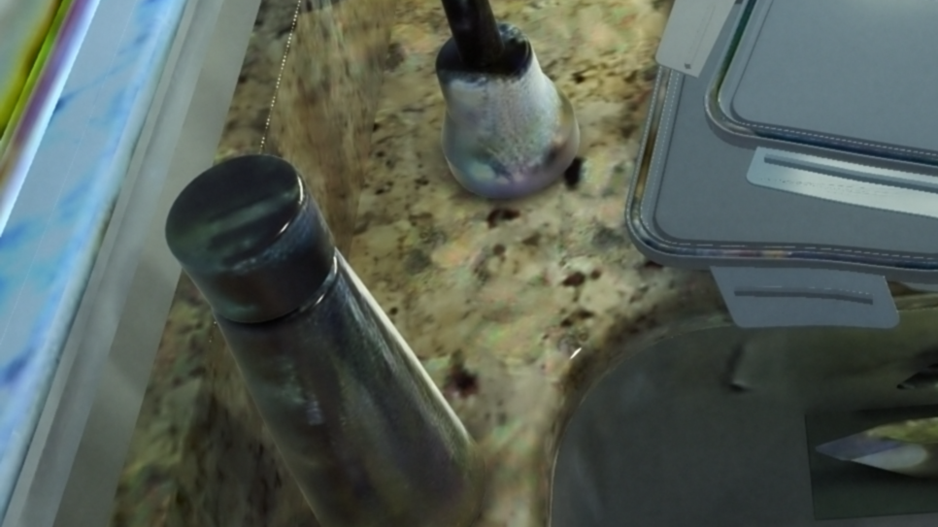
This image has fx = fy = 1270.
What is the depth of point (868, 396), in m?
0.660
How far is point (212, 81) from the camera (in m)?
0.569
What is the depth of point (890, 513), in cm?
62.9
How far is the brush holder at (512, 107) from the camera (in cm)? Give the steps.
True size ≈ 6.7 cm
Edge pixels: (441, 130), (563, 92)
Size in pixels = √((563 − 441)² + (130 − 92)²) = 128 px
Distance = focal length × true size ÷ size in pixels = 1270 × 6.7 ÷ 128 = 66.5 cm
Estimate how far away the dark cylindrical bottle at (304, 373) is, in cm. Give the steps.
True size ≈ 5.7 cm
Edge pixels: (255, 402), (392, 324)
Size in pixels = √((392 − 255)² + (402 − 324)²) = 158 px
Distance = focal length × true size ÷ size in pixels = 1270 × 5.7 ÷ 158 = 45.8 cm
